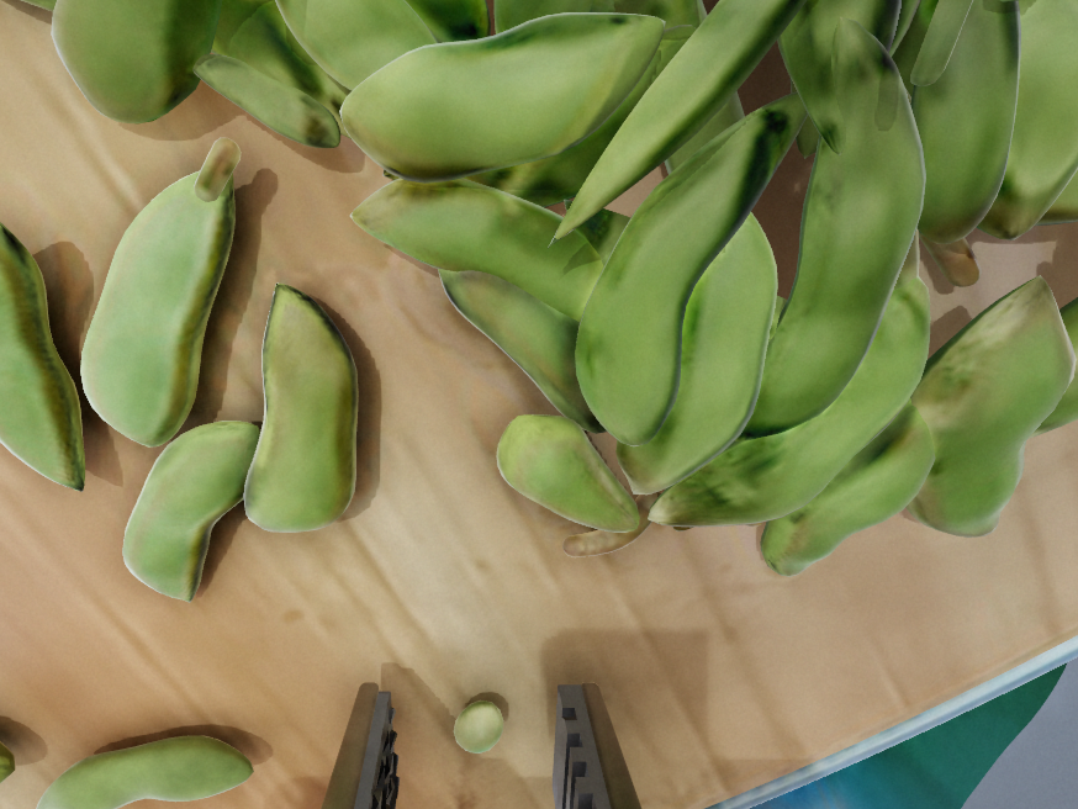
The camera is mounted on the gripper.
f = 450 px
Distance between the bean at (475, 723) and the green pod at (142, 765) please
(1) 0.119 m
(2) 0.063 m
-> 2
How long is the green pod at (142, 765), measured along its longest visible side?
(1) 0.063 m
(2) 0.016 m
(3) 0.025 m
(4) 0.039 m
-> 4
